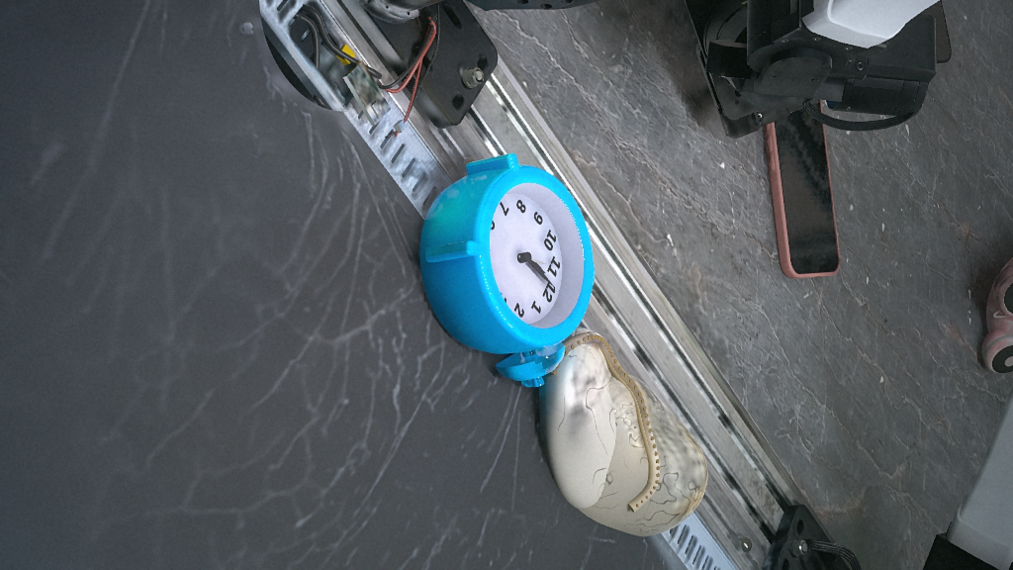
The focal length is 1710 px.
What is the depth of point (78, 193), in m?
0.799
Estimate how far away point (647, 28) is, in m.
1.175
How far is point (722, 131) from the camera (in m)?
1.231
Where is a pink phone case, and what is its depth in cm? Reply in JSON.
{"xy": [777, 218], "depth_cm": 126.3}
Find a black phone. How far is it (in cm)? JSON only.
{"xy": [806, 141], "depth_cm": 129.7}
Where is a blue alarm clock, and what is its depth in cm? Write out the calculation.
Position in the image: (475, 236)
Edges: (433, 202), (582, 318)
Apparent size = √((582 - 433)² + (318 - 202)²) = 189 px
Real size ≈ 11.1 cm
Depth = focal length · real size / apparent size = 1710 · 11.1 / 189 = 100.4 cm
